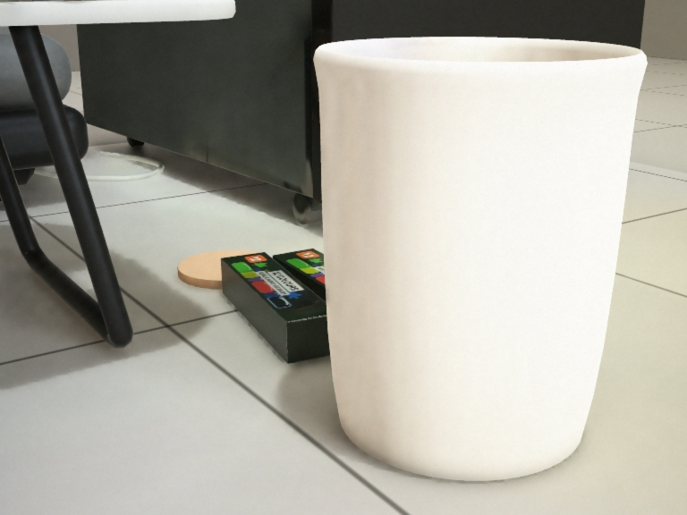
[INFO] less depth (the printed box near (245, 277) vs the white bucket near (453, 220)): the white bucket
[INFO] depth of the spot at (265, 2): 940 millimetres
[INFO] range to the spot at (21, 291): 772 millimetres
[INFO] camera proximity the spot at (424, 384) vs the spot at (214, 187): the spot at (424, 384)
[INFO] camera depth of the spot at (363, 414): 497 millimetres
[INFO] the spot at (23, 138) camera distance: 1001 millimetres
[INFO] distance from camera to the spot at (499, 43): 562 millimetres
